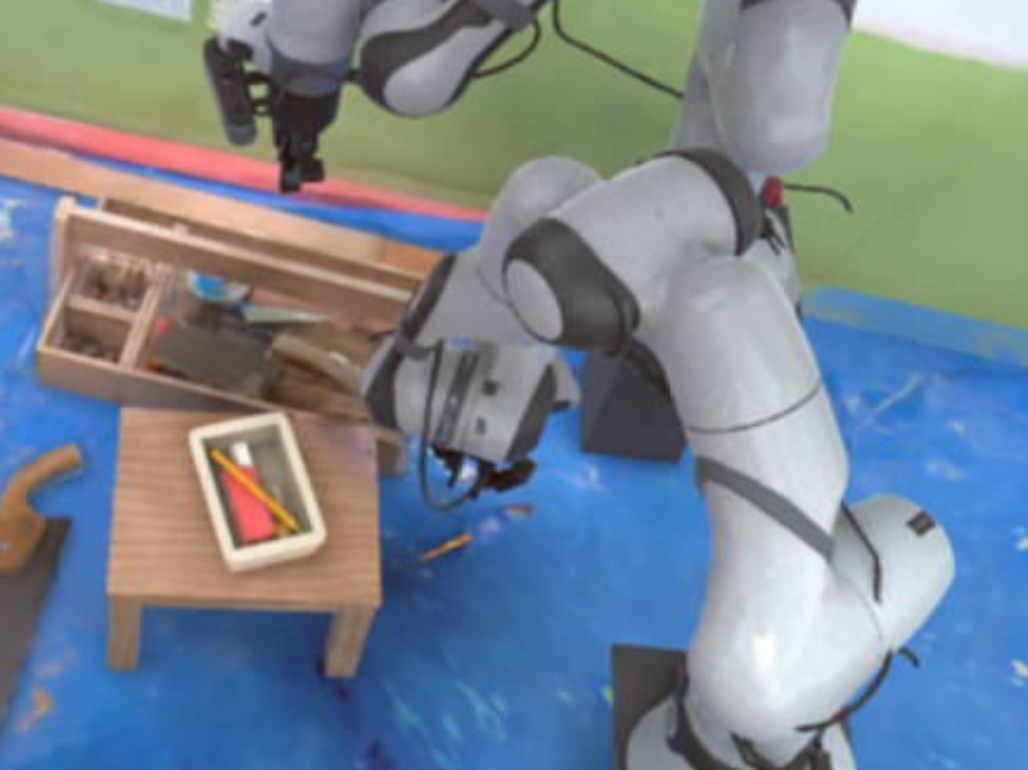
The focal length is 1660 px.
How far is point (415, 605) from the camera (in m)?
2.015
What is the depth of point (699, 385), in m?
1.216
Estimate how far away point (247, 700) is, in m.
1.906
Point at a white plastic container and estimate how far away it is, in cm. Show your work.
Pixel: (297, 496)
Endpoints: (237, 419), (279, 561)
Size in the image = √((279 - 237)² + (561 - 419)²) = 148 px
Physical size ≈ 16.9 cm
Depth = focal length × physical size / size in the image = 1660 × 16.9 / 148 = 189.6 cm
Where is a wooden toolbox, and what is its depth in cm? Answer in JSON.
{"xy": [252, 264], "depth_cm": 204.8}
